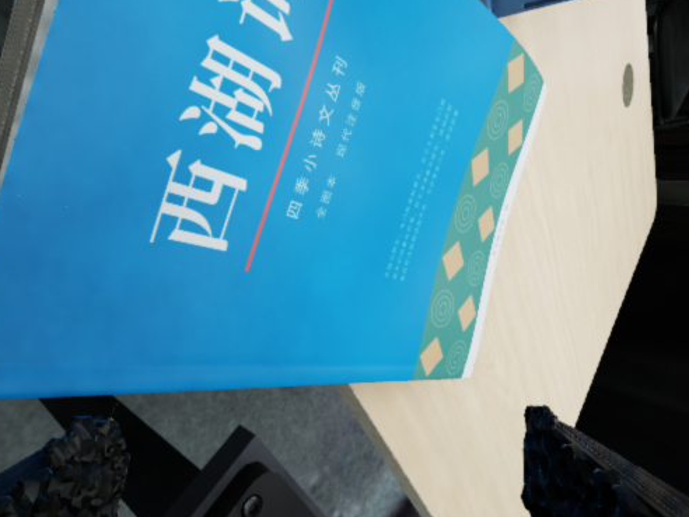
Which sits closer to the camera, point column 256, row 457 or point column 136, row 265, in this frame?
Point column 136, row 265

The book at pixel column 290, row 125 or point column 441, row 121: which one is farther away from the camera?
Point column 441, row 121

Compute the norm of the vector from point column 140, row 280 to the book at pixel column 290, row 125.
~6.2 cm

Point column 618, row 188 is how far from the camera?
~55.6 cm

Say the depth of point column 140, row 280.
~12.3 cm

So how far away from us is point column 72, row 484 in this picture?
~7.7 cm

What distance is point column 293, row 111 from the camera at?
~14.1 cm

